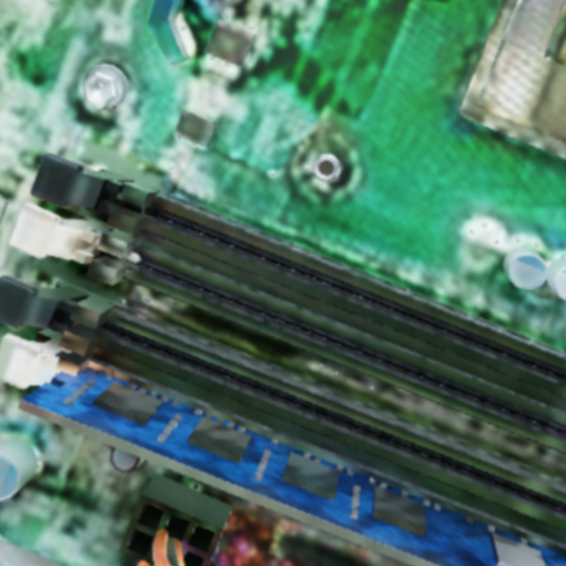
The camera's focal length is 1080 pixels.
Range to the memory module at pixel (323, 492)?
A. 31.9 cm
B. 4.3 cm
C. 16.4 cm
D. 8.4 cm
C
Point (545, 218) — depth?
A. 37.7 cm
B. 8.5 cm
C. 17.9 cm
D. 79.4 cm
C
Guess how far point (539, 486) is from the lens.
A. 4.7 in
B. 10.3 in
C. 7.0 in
C
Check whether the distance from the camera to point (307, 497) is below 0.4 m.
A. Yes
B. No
A
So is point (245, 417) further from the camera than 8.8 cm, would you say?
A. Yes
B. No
A
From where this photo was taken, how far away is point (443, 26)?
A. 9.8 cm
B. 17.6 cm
B
